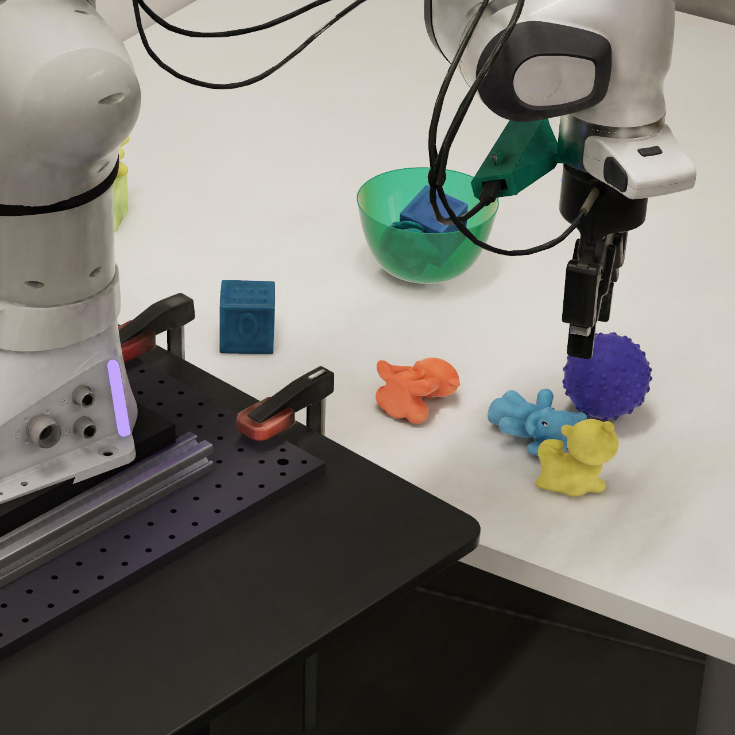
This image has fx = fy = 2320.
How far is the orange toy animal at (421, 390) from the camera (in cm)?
229.1
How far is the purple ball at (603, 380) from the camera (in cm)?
221.2
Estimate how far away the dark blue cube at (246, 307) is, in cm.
241.5
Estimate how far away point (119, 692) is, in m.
1.72
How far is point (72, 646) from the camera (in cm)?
176.4
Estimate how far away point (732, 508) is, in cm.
212.8
